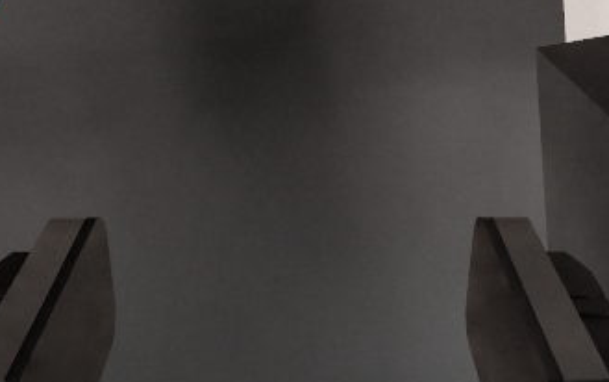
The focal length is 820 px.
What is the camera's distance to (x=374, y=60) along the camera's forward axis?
61.2 cm

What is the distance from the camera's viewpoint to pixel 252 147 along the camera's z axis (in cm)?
64.0

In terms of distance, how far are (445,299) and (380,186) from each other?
0.403ft

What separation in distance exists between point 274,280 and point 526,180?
22.3 centimetres

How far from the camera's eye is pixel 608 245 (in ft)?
1.101

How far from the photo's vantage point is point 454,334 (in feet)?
2.364

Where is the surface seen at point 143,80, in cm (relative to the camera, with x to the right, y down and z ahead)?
(-12.1, -8.3, 61.4)

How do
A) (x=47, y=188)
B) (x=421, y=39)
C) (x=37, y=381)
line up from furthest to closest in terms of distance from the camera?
(x=47, y=188) → (x=421, y=39) → (x=37, y=381)

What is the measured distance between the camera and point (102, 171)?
645mm

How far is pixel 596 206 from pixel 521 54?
11.69 inches

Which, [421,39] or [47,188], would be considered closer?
[421,39]

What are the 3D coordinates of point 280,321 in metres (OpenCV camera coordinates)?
(-0.021, 0.112, 0.710)

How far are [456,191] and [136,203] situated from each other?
0.258 m

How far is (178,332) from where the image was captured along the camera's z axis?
28.00 inches

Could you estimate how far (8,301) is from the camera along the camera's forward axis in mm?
98

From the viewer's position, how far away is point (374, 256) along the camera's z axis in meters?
0.685

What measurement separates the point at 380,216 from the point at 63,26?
0.286 meters

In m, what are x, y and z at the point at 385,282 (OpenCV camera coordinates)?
(0.069, 0.077, 0.696)

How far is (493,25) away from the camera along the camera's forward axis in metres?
0.603

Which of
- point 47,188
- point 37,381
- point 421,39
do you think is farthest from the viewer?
point 47,188

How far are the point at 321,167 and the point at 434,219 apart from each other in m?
0.104
